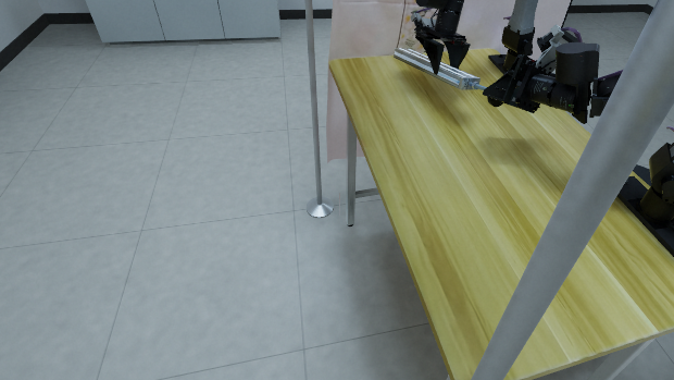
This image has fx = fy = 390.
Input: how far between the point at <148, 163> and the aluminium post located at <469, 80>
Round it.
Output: 1.66 m.
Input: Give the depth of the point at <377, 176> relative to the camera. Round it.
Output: 0.85 m.
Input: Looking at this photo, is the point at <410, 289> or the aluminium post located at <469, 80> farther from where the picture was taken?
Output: The point at <410, 289>.
